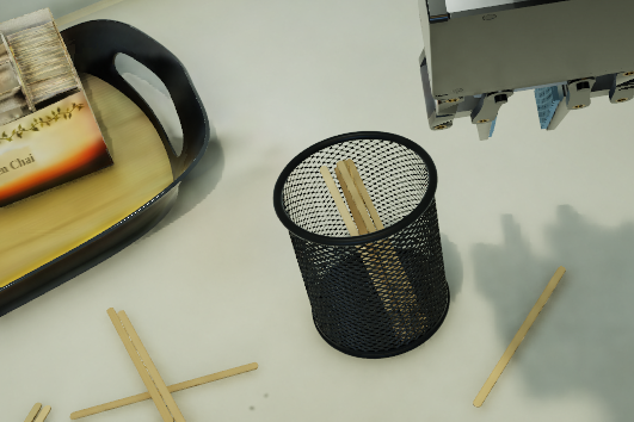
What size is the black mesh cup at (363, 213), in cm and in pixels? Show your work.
Actual size ≈ 13.1 cm
Opposite edges: (336, 135), (411, 350)
Size in the image = √((411 − 336)² + (350 − 135)²) = 228 px
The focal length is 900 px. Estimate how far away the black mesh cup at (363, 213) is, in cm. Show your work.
Depth = focal length × actual size / size in the image = 900 × 13.1 / 228 = 51.7 cm
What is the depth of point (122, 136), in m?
0.72
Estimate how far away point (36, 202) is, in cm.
66.9
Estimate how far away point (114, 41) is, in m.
0.78
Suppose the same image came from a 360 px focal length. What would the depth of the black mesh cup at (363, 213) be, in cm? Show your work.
Depth = focal length × actual size / size in the image = 360 × 13.1 / 228 = 20.7 cm
